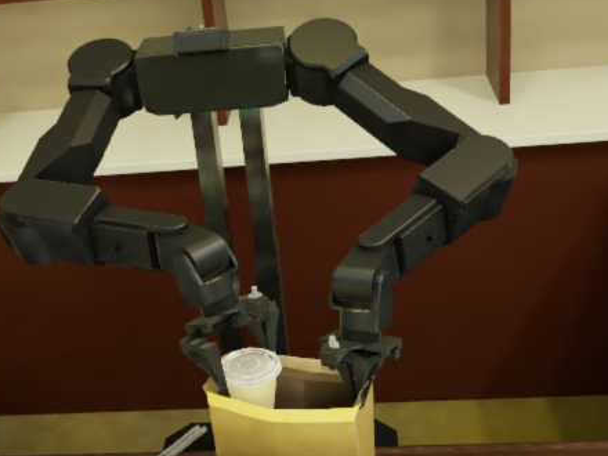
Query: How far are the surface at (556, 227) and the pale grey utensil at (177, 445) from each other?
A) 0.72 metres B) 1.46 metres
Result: B
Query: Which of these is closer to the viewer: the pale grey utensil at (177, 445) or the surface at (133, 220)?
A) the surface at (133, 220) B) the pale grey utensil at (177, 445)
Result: A
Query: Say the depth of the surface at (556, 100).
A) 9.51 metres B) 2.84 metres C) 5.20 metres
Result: B
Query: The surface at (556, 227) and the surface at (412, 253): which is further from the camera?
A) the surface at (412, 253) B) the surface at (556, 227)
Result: B
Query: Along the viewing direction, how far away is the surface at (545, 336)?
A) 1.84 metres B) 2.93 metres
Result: B
